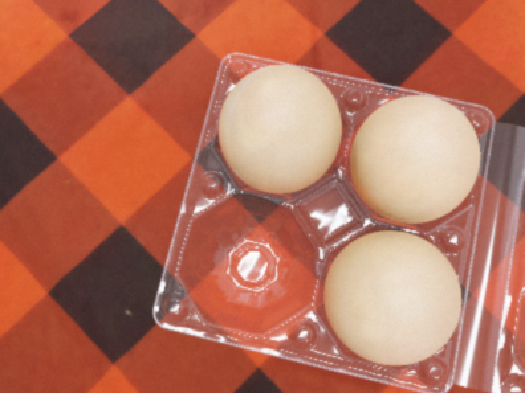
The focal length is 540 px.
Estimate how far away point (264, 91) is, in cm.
16.7
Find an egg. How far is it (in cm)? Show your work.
Location: (395, 148)
Edges: (350, 159), (479, 159)
Apparent size = 479 - 350 = 129 px
Real size ~ 4.3 cm
Distance from the camera = focal length * real size / apparent size = 540 * 4.3 / 129 = 18.0 cm
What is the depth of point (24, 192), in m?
0.230
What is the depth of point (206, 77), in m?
0.240
